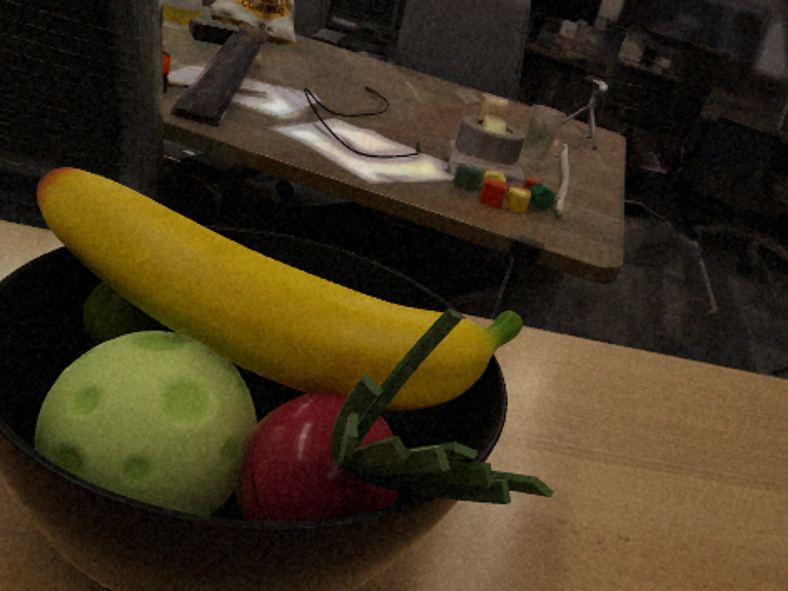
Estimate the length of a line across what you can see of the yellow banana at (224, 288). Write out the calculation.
Real size ~ 3.4 cm
Opposite edges: (202, 343), (242, 245)
Size in pixels = sqrt((242 - 202)**2 + (343 - 245)**2) = 106 px
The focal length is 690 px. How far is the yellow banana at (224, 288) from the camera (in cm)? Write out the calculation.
Distance = focal length * real size / size in pixels = 690 * 3.4 / 106 = 22.1 cm
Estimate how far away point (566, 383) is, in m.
0.392
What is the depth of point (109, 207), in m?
0.226
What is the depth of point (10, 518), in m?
0.224
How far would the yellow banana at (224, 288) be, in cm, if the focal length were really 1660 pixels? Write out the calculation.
Distance = focal length * real size / size in pixels = 1660 * 3.4 / 106 = 53.2 cm
